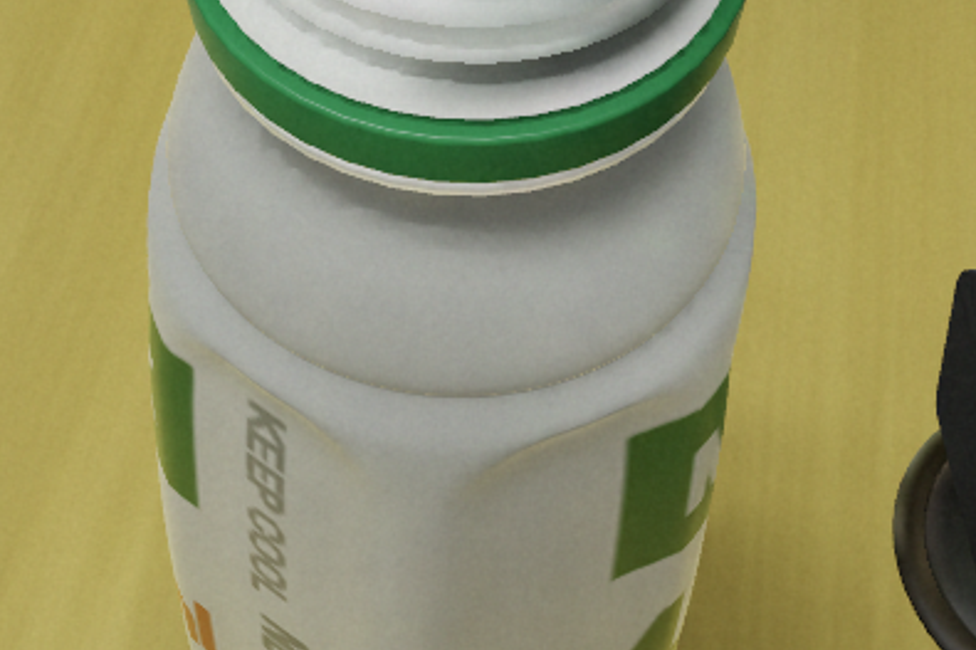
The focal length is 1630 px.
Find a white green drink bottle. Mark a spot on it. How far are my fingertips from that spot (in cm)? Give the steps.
Where the fingertips would meet: pixel (422, 349), depth ≈ 13.7 cm
White green drink bottle: pixel (354, 418), depth ≈ 12.5 cm
Forward = object depth − fingertip depth = 12.5 − 13.7 = -1.2 cm
Right of the fingertips ≈ -0.5 cm
Down from the fingertips ≈ 0.4 cm
Total distance = √(forward² + right² + down²) = √((-1.2)² + (-0.5)² + 0.4²) = 1.4 cm
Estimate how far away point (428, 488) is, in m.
0.128
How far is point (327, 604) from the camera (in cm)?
15.2
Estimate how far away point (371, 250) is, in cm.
11.7
